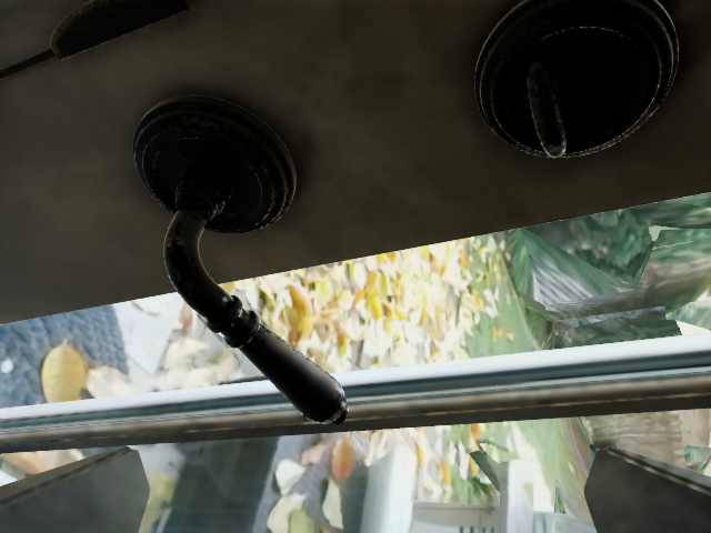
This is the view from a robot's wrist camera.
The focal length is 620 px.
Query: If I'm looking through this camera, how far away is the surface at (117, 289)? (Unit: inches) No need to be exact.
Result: Roughly 13 inches
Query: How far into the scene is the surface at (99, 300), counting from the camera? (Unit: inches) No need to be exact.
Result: Roughly 14 inches
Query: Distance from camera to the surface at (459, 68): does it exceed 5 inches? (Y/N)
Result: Y
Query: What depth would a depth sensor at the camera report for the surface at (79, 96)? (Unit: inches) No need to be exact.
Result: Roughly 10 inches
